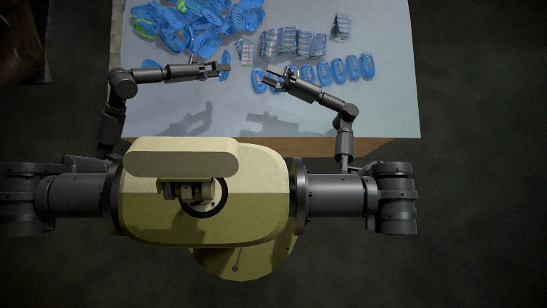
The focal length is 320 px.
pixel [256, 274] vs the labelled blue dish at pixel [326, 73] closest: labelled blue dish at pixel [326, 73]
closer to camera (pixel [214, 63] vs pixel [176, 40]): pixel [214, 63]
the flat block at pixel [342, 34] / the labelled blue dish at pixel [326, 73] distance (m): 0.2
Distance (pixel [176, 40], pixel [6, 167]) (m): 0.8
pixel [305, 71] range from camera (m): 1.3
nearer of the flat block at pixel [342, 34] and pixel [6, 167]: pixel [6, 167]
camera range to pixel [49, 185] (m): 0.6
